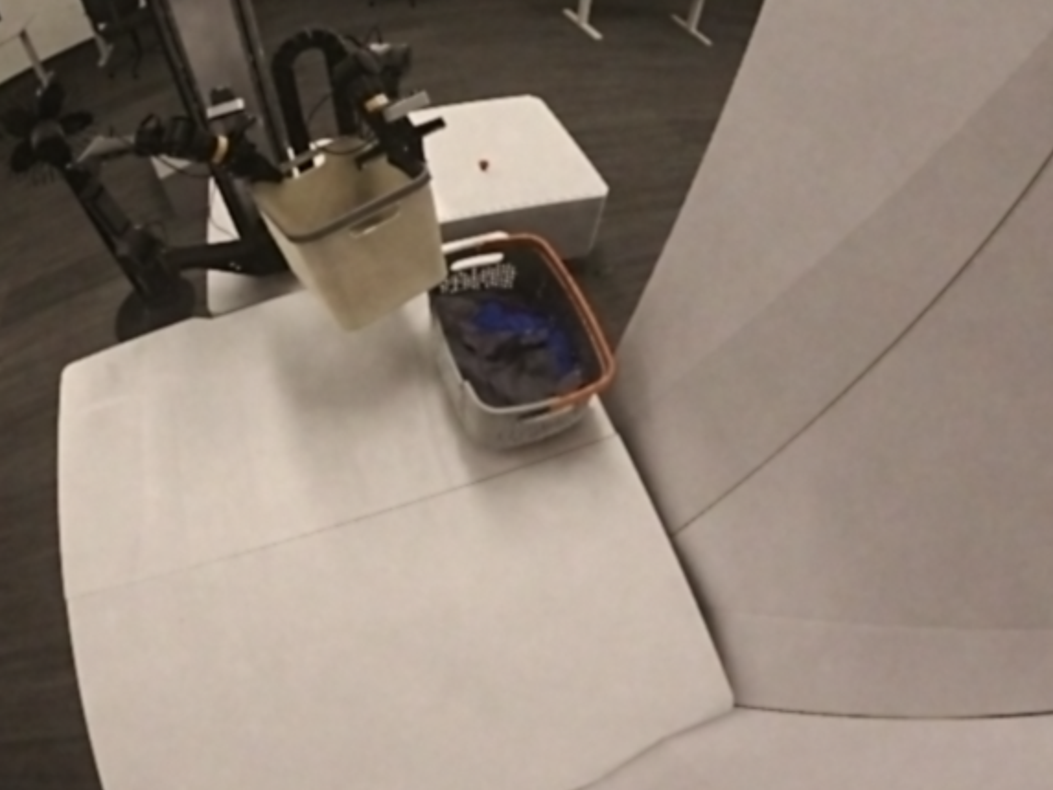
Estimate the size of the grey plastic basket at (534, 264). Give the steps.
True span ~ 40.4 cm
Edge pixels: (473, 241), (555, 432)
Span in pixels = sqrt((555 - 473)**2 + (432 - 241)**2) = 208 px
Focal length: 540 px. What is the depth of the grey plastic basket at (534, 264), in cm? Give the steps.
Depth = focal length * true span / span in pixels = 540 * 40.4 / 208 = 104.9 cm
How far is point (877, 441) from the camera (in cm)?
44.9
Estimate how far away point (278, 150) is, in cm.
114.5
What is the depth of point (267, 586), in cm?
90.6
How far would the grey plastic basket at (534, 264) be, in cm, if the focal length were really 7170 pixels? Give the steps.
Depth = focal length * true span / span in pixels = 7170 * 40.4 / 208 = 1392.6 cm
